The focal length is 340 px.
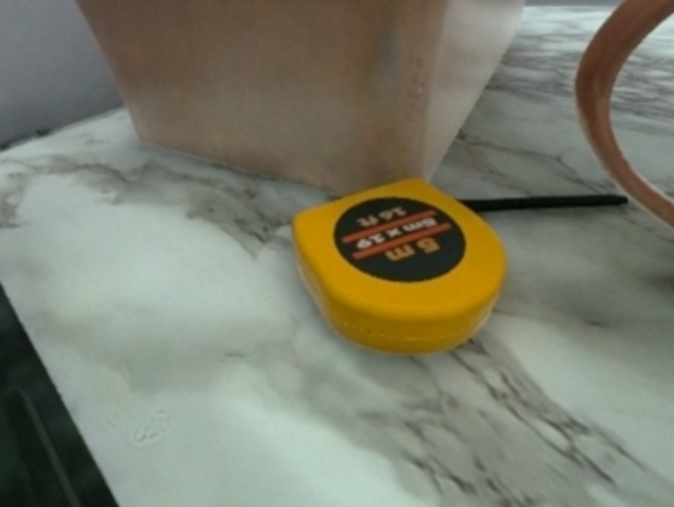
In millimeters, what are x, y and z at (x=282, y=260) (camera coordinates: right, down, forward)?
(-23, 0, 129)

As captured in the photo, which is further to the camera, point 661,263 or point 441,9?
point 661,263

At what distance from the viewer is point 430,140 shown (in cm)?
14.4

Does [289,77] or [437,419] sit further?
[289,77]

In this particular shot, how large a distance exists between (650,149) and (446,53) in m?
0.132

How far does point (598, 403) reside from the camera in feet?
0.312

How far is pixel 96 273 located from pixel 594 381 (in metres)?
0.163

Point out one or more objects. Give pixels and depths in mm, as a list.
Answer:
- yellow tape measure (383, 279): 95 mm

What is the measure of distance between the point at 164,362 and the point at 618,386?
12.1cm

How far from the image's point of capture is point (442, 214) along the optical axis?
0.115 m

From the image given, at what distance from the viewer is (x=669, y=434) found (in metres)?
0.091

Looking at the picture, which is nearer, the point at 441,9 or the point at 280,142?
the point at 441,9

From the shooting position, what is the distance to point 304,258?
105 millimetres

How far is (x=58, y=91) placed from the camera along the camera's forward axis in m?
0.269

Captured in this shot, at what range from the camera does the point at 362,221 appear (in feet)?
0.369

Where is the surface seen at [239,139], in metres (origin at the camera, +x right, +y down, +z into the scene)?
(-0.051, -0.060, 0.159)

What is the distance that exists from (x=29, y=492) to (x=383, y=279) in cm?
9.6

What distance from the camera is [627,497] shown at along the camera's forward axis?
82 mm
